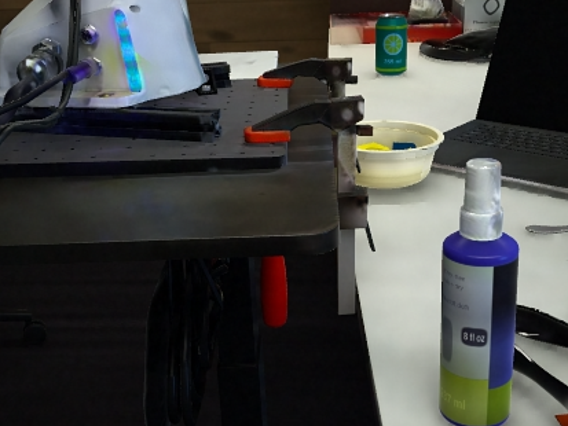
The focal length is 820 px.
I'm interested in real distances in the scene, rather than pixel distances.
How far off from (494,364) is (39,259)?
32.2 centimetres

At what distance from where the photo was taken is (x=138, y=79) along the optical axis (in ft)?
2.490

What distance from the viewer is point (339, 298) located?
0.792 m

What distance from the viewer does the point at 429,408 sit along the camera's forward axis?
24.26 inches

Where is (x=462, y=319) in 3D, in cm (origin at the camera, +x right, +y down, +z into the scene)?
(12.1, 7.2, 55.9)

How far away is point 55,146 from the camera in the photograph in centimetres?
73.8

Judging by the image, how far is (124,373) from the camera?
2.082 m

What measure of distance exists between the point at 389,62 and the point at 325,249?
3.946ft

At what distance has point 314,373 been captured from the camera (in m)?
2.052

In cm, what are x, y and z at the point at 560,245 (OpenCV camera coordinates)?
(29.6, 3.5, 88.6)

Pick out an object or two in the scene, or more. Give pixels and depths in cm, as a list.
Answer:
- blue spray bottle [490, 364]: 56.7 cm

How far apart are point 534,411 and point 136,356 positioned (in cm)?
166.4

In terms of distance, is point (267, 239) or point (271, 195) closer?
point (267, 239)

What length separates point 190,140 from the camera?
0.736 metres

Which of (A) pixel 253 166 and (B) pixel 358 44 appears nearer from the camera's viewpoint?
(A) pixel 253 166

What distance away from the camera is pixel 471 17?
82.35 inches

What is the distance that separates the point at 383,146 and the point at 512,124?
273 millimetres

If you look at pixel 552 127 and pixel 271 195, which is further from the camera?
pixel 552 127
